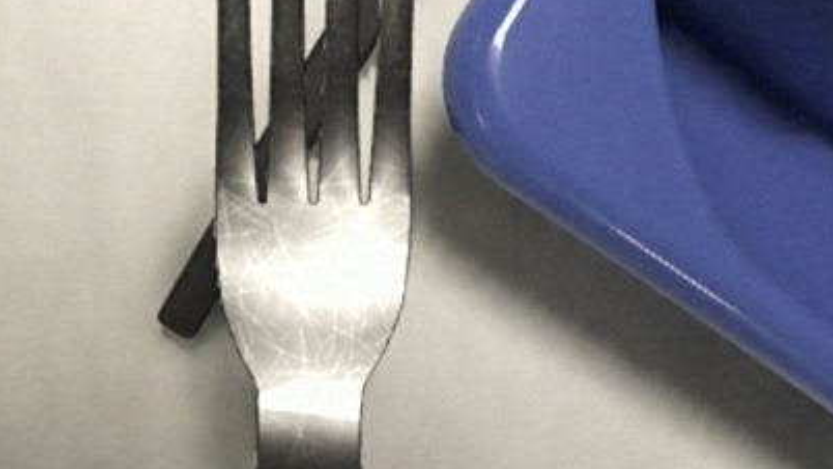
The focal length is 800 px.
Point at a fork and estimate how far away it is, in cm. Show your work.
Pixel: (332, 310)
Opposite edges: (228, 326), (395, 328)
Span in pixels = √((395 − 228)² + (328 − 326)²) = 167 px
Real span ≈ 1.7 cm
Distance = focal length × real span ÷ span in pixels = 800 × 1.7 ÷ 167 = 8.1 cm
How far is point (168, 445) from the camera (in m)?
0.162
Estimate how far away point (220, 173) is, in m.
0.084
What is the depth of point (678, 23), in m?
0.169
